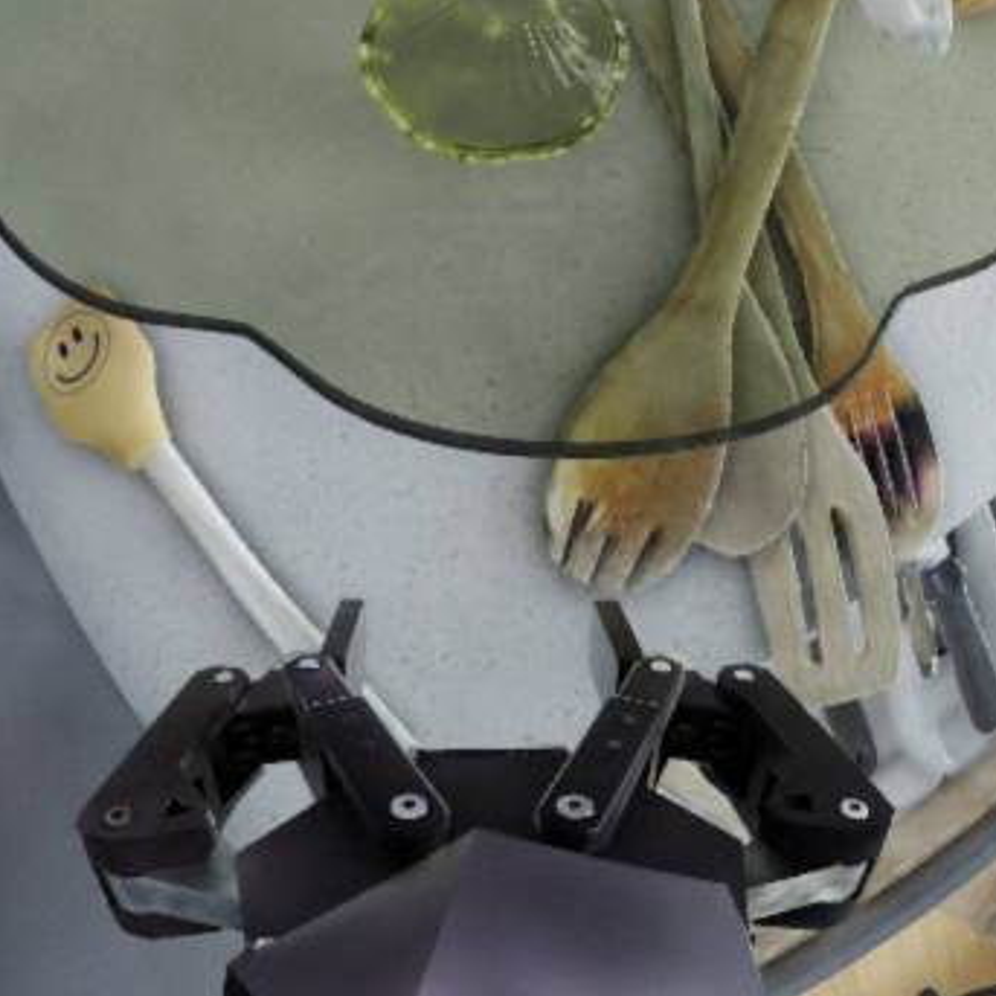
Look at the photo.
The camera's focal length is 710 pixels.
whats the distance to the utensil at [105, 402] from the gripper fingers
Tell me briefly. I estimate 6.4 in.
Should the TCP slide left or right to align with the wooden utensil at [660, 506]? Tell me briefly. I'd say right.
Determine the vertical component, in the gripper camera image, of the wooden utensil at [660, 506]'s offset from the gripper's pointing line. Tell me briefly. Roughly 0.8 in up.
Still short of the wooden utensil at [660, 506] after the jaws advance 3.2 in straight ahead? no
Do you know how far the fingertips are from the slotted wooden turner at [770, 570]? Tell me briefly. roughly 4.8 in
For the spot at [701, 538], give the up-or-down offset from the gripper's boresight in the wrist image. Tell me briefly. Just 0.3 in up.
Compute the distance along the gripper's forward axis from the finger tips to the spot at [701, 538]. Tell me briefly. Around 2.0 in forward.
